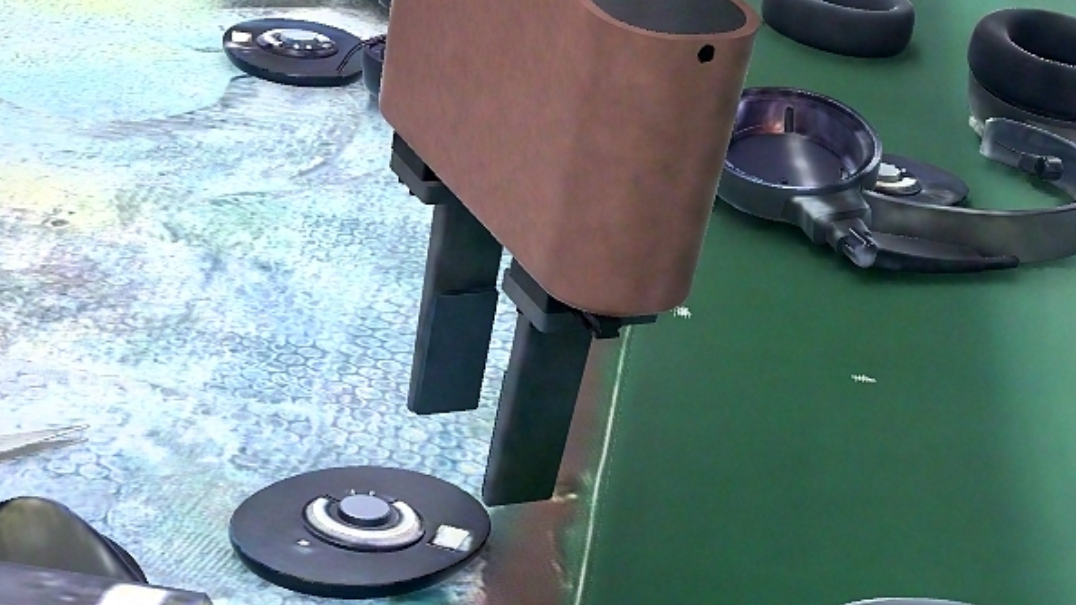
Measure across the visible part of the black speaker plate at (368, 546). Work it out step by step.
True size ≈ 9.0 cm
Edges: (228, 532), (490, 532)
Size in the image = 490 - 228 = 262 px
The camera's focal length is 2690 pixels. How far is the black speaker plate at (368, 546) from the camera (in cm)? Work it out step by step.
Distance = focal length * true size / size in the image = 2690 * 9.0 / 262 = 92.4 cm
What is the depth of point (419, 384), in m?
0.83
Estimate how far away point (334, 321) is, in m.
1.08
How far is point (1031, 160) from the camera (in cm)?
135.4
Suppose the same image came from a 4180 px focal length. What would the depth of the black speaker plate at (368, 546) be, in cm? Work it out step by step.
Distance = focal length * true size / size in the image = 4180 * 9.0 / 262 = 143.6 cm
